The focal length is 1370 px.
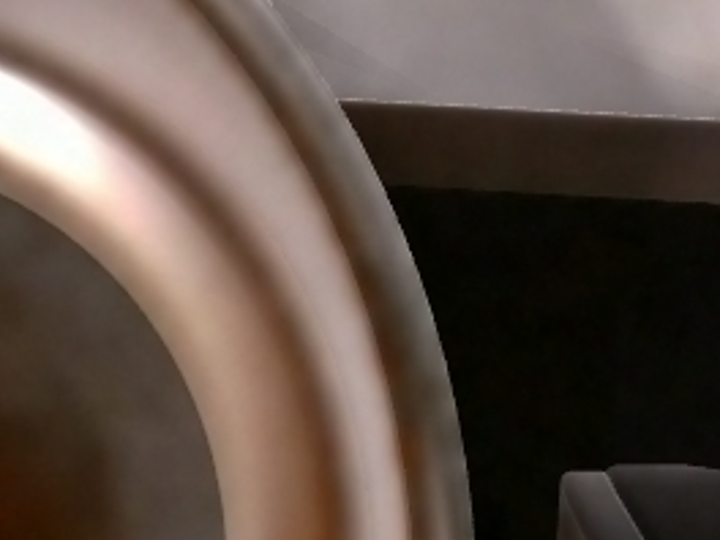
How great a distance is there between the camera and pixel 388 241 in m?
0.081

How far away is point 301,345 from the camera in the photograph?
0.417 ft

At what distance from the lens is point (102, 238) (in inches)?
5.26

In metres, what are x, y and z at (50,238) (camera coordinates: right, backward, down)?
(-0.030, -0.134, -0.003)

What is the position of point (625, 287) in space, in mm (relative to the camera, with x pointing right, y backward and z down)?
(26, -134, 2)

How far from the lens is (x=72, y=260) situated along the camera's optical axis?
0.133 m

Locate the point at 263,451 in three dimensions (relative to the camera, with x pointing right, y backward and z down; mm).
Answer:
(-9, -129, 17)

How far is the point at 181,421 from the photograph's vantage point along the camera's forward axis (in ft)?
0.429

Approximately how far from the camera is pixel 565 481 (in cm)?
6.3

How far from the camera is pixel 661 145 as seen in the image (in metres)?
0.137

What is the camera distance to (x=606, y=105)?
5.58 inches

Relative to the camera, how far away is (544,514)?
131 millimetres
